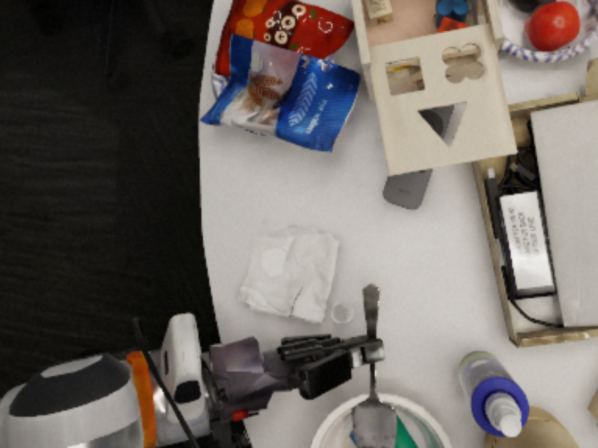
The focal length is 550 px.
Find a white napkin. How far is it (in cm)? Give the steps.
Location: (297, 284)
Opposite edges: (279, 314), (299, 226)
Span in the image = sqrt((299 - 279)^2 + (314 - 226)^2) = 90 px
Real span: about 10.7 cm
Distance = focal length * real span / span in the image = 550 * 10.7 / 90 = 65.4 cm
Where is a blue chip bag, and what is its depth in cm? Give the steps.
Location: (313, 99)
Opposite edges: (270, 135), (295, 51)
Span in the image = sqrt((295 - 270)^2 + (135 - 51)^2) = 88 px
Real span: about 10.2 cm
Distance = focal length * real span / span in the image = 550 * 10.2 / 88 = 63.8 cm
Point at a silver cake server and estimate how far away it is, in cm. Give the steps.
Location: (375, 439)
Opposite edges: (351, 419), (396, 419)
Span in the image = 396 - 351 = 45 px
Real span: about 4.7 cm
Distance = focal length * real span / span in the image = 550 * 4.7 / 45 = 57.4 cm
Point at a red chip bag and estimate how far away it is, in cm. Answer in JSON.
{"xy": [316, 35], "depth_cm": 63.4}
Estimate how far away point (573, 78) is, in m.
0.65
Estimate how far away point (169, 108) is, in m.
1.55
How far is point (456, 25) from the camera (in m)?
0.61
